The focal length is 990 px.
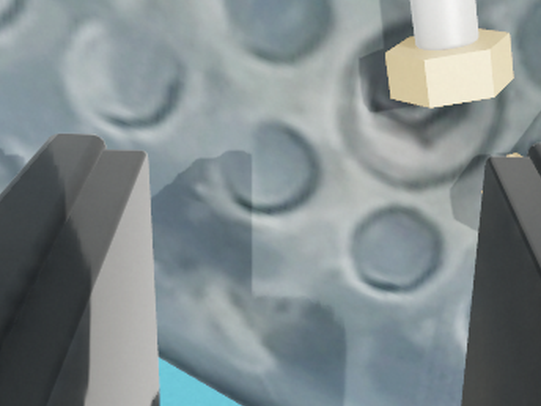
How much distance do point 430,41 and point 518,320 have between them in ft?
0.224

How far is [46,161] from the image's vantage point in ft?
0.218

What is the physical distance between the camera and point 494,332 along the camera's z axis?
6.6 centimetres

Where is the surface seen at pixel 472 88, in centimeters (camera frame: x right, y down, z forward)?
(2.5, -1.4, 12.0)

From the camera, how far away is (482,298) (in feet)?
0.233

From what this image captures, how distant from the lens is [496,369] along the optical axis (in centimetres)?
6.6

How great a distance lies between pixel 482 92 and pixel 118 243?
0.071m

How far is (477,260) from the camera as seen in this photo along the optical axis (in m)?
0.073

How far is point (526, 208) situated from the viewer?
0.062 meters

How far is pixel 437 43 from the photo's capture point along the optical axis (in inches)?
4.77

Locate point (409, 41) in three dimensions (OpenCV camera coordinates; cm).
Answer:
(1.8, -2.1, 12.9)

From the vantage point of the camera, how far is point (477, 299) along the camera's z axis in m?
0.073

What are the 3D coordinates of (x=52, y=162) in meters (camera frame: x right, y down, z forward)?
(-0.014, -0.003, 0.066)

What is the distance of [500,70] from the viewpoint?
0.122 meters
